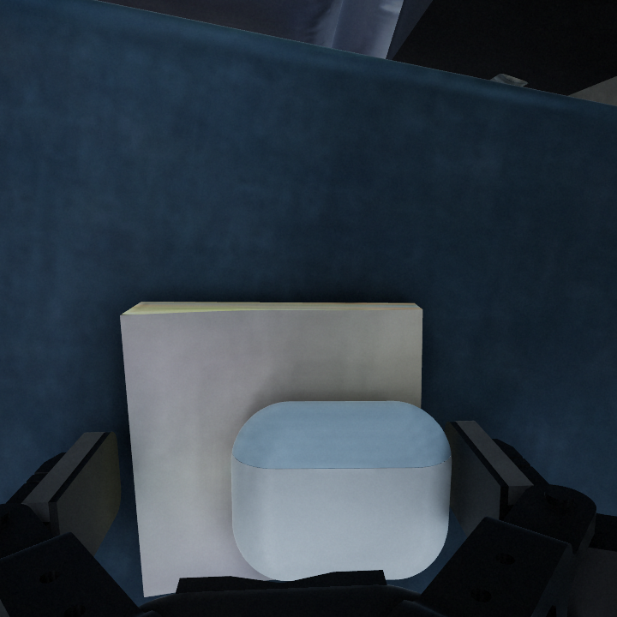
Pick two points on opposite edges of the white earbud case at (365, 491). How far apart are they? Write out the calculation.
Actual size ~ 5.2 cm
Edge pixels: (231, 491), (450, 491)
Apparent size = 450 - 231 = 219 px
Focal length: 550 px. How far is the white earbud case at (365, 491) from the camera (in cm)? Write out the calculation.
Depth = focal length * actual size / apparent size = 550 * 5.2 / 219 = 13.1 cm
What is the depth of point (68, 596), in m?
0.069
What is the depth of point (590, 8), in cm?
29.9
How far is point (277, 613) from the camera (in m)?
0.074
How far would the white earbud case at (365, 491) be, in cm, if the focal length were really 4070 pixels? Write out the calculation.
Depth = focal length * actual size / apparent size = 4070 * 5.2 / 219 = 96.6 cm
